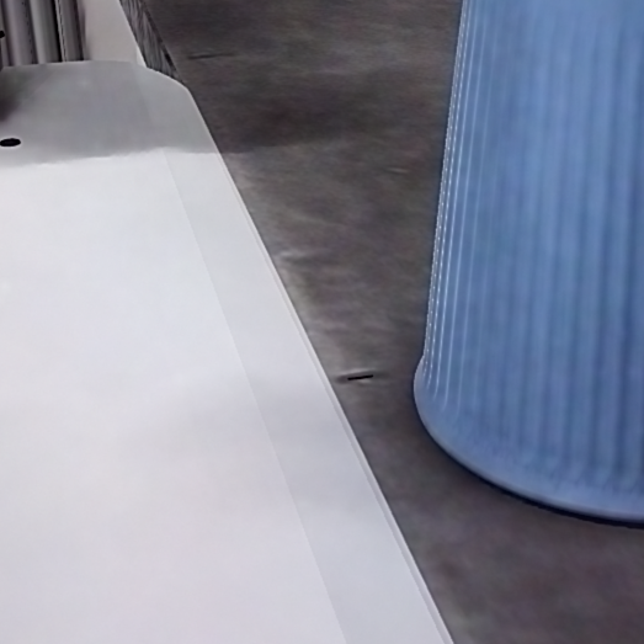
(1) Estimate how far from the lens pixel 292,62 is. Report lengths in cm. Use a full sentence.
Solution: Pixel 292,62 lies at roughly 45.0 centimetres from the camera.
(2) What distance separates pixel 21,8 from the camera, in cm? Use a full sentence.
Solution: The distance from the camera to pixel 21,8 is 140.3 centimetres.
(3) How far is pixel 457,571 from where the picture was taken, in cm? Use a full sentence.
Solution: The range from the camera to pixel 457,571 is 21.3 centimetres.
